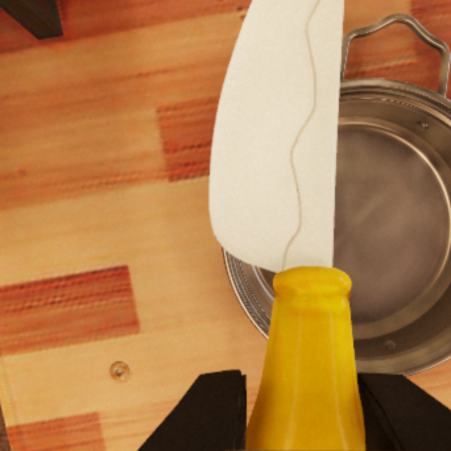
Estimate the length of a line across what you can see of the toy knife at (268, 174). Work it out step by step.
True size ~ 2.5 cm
Endpoints: (209, 176), (336, 172)
Size in pixels = sqrt((336 - 209)**2 + (176 - 172)**2) = 127 px
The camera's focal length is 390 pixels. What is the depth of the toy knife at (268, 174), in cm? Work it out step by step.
Depth = focal length * true size / size in pixels = 390 * 2.5 / 127 = 7.7 cm
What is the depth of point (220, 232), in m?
0.080
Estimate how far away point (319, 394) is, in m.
0.075
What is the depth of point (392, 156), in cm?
15.2
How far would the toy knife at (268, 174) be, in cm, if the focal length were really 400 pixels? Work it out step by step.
Depth = focal length * true size / size in pixels = 400 * 2.5 / 127 = 7.9 cm
